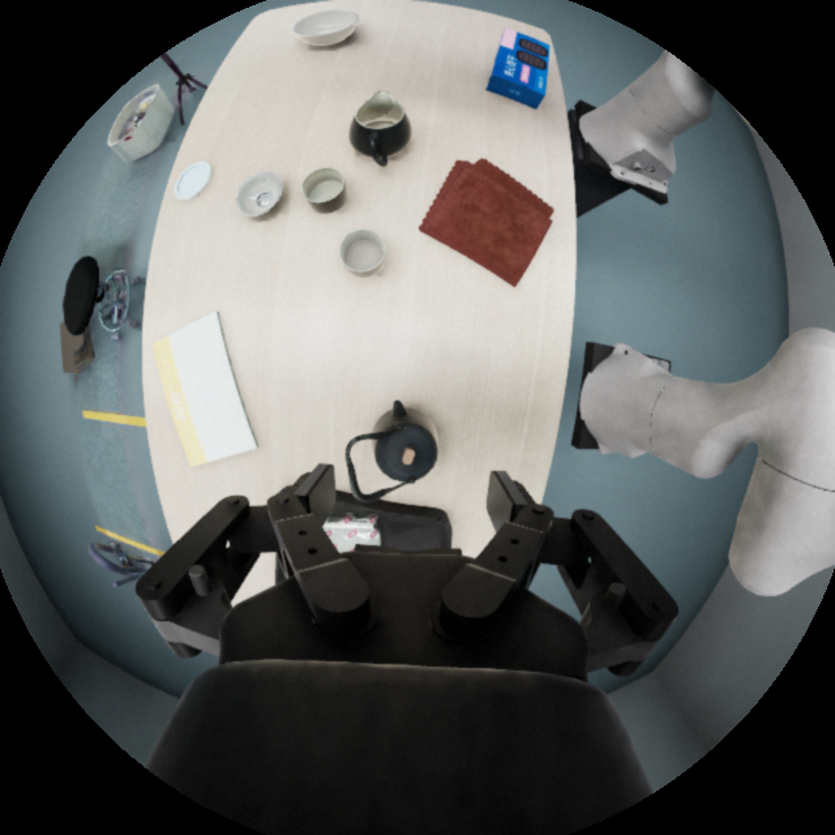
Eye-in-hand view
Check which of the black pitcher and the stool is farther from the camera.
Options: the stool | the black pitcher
the stool
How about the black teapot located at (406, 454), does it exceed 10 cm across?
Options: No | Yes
No
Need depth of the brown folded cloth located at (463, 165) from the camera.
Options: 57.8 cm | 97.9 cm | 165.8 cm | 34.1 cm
34.1 cm
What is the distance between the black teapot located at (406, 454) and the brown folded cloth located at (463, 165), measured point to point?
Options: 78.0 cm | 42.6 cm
42.6 cm
